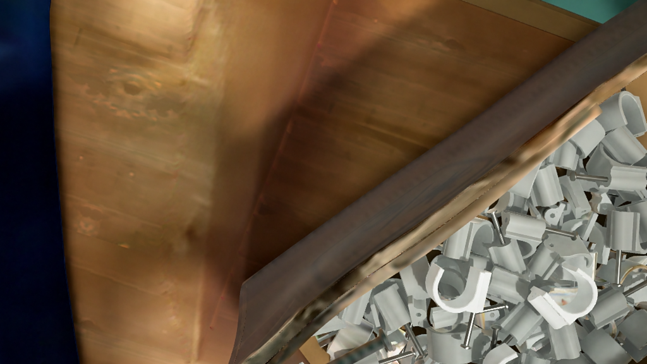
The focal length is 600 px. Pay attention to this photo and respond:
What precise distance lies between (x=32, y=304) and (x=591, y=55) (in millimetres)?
239

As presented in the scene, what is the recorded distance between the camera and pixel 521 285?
23.9 cm

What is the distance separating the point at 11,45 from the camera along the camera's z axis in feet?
0.790

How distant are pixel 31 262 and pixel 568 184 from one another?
0.730ft

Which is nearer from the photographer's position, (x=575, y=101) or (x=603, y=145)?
(x=575, y=101)

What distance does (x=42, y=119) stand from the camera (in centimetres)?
24.4

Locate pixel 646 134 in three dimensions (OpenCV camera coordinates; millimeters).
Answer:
(143, -21, 265)

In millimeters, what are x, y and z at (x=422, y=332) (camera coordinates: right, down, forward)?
(43, 66, 262)

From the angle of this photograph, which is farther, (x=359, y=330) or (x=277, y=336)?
(x=359, y=330)

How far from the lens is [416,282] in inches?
9.29

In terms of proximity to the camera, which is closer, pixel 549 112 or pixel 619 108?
pixel 549 112

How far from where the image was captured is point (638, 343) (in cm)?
24.5

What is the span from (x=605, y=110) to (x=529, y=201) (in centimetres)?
4.8

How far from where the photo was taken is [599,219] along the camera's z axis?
0.265 meters

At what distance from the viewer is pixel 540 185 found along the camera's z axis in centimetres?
24.0

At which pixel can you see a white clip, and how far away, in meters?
(560, 314), 0.224 meters

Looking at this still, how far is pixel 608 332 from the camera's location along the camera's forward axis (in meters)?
0.253

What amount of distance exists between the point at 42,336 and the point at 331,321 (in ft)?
0.394
